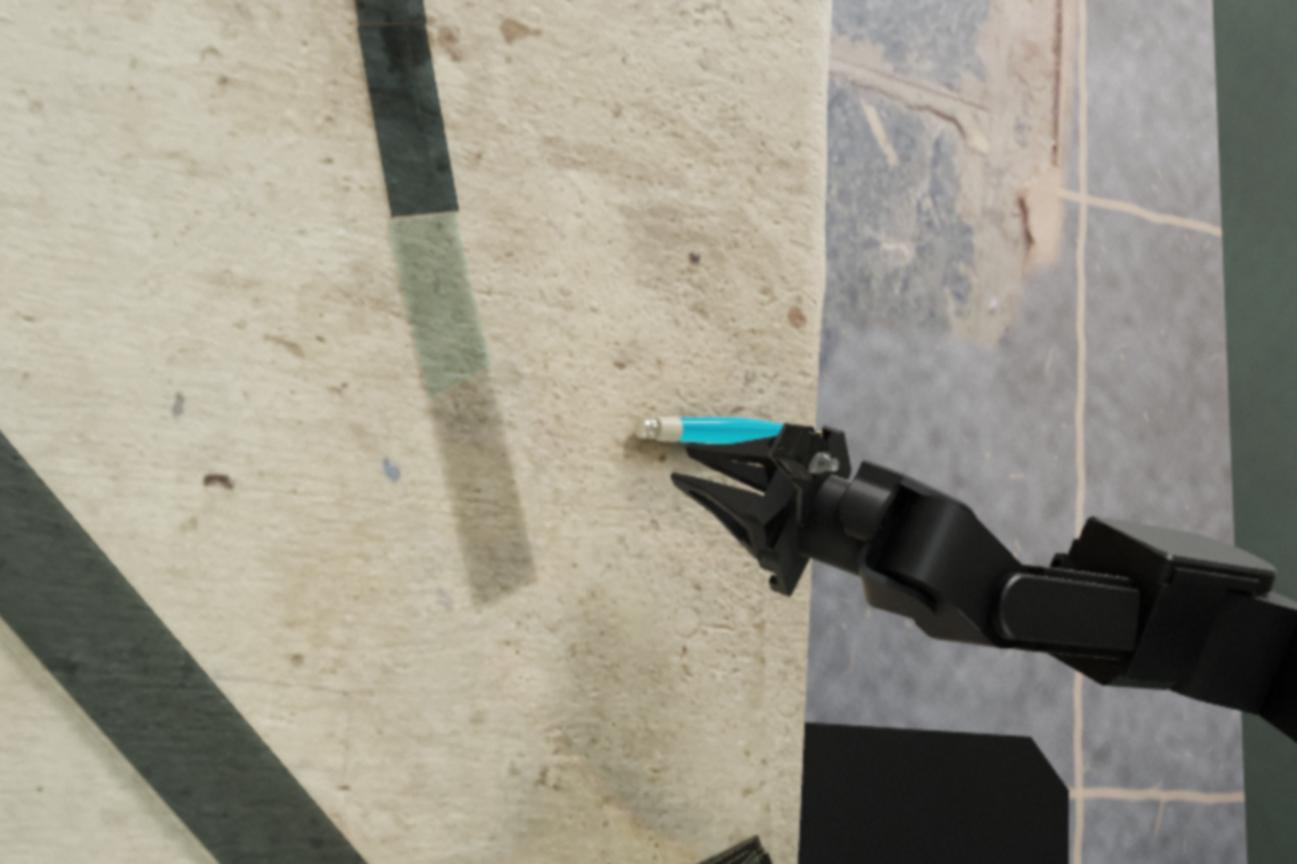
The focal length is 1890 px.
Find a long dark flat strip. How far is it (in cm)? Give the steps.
Location: (222, 789)
Endpoints: (112, 743), (202, 667)
Apparent span = sqrt((202 - 112)**2 + (743 - 667)**2) = 118 px
Actual span ~ 6.9 cm
Depth = focal length * actual span / apparent span = 1890 * 6.9 / 118 = 110.5 cm
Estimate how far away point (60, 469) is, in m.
1.128
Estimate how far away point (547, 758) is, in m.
1.279
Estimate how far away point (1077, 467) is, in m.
2.698
